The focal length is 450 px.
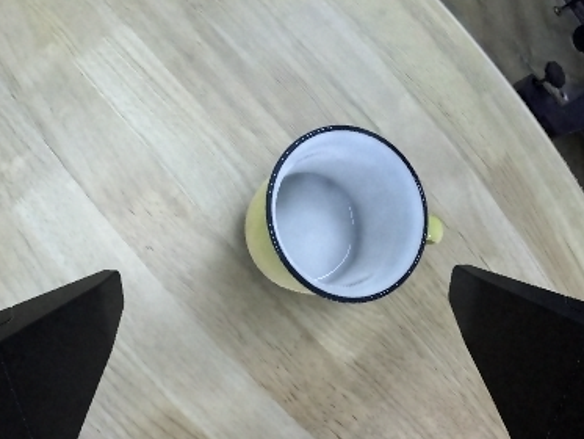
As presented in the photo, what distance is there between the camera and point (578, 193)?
42.1cm

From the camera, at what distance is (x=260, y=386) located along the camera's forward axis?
11.42 inches

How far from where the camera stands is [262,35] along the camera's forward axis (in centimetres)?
33.0

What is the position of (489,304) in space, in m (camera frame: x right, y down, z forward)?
(0.045, 0.020, 0.093)

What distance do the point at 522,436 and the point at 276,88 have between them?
29.4 centimetres

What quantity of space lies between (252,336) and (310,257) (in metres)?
0.066

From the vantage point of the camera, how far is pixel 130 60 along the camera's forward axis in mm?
295

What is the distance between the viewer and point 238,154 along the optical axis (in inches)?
12.20

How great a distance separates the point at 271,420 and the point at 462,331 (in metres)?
0.222

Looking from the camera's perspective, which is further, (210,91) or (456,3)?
(456,3)

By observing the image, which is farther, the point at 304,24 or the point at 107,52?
the point at 304,24

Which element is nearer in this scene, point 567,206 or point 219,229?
point 219,229

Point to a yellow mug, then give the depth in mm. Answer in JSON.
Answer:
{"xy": [315, 237], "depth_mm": 306}

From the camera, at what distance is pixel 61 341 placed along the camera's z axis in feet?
0.250

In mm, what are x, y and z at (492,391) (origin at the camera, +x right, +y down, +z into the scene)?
(46, 40, 91)

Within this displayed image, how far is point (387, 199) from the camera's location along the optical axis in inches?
10.80

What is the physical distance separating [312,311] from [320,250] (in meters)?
0.044

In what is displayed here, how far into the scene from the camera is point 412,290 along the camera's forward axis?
336 mm
